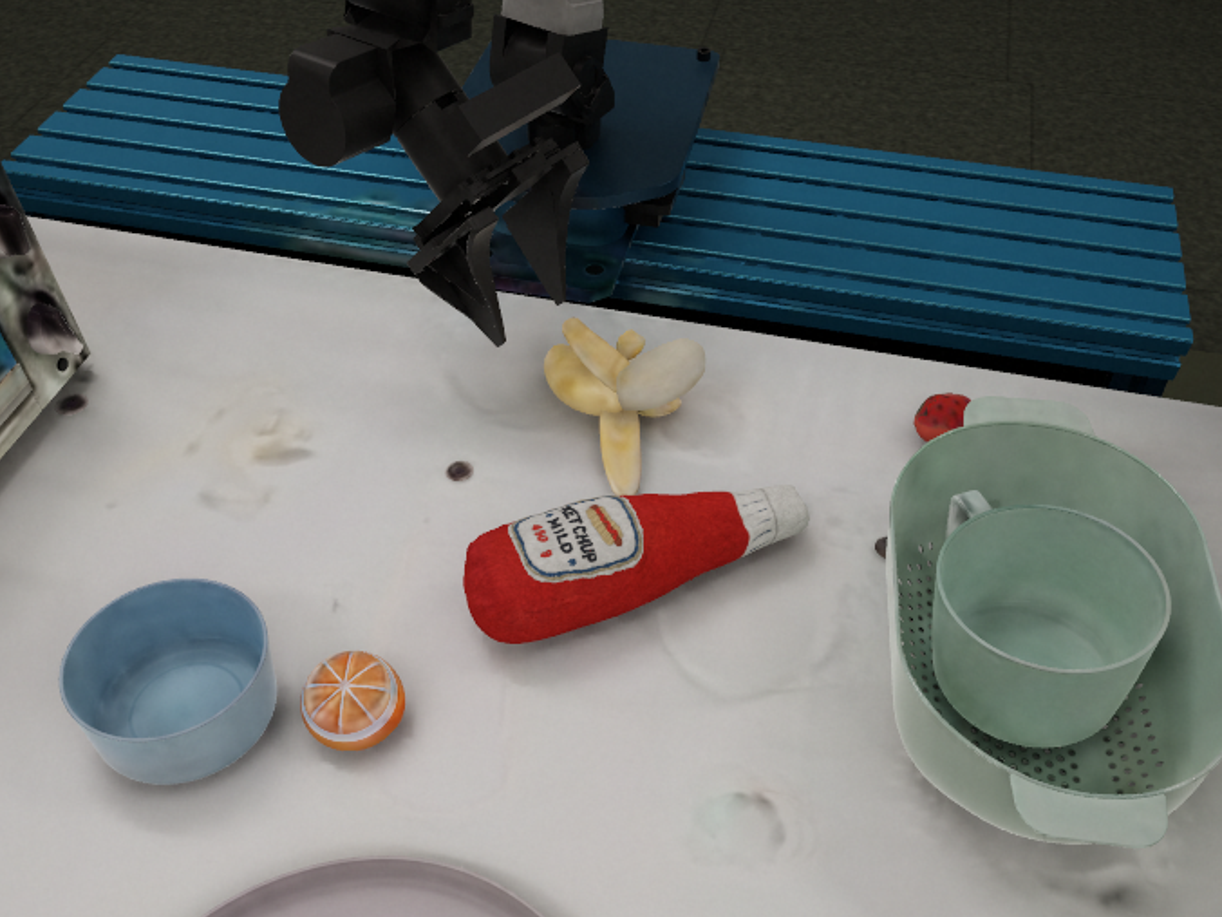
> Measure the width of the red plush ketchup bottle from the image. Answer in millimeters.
69 mm
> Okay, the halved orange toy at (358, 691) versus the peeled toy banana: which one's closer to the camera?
the halved orange toy
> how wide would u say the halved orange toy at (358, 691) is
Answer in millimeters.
59 mm
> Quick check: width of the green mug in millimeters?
117 mm
